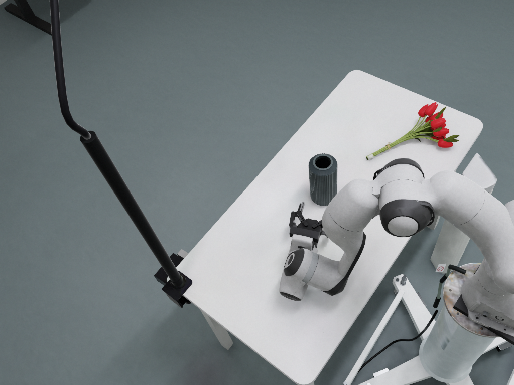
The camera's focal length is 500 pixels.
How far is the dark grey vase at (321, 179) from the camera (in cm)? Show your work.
Real size ≈ 9.4 cm
Edge pixels: (309, 179), (337, 179)
Apparent size = 337 - 309 = 28 px
Distance from the camera = focal length × real size / apparent size = 500 × 9.4 / 28 = 167.9 cm
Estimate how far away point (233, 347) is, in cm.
228.1
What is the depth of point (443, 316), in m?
1.66
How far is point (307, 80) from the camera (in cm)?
319.0
